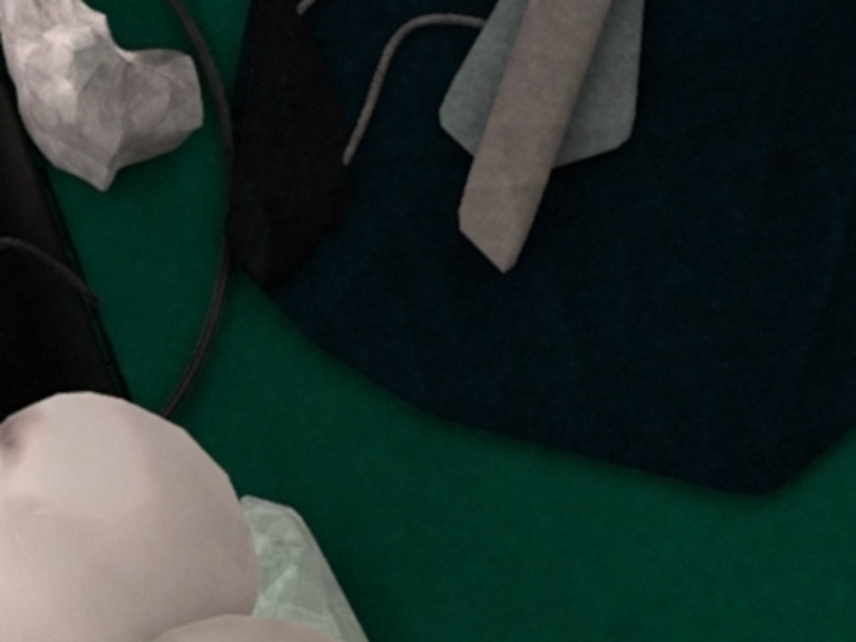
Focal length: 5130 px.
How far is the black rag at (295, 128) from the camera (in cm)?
249.3
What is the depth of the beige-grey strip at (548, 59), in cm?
246.5
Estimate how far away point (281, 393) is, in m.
2.391
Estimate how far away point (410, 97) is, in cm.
247.3
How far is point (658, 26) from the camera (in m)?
2.509
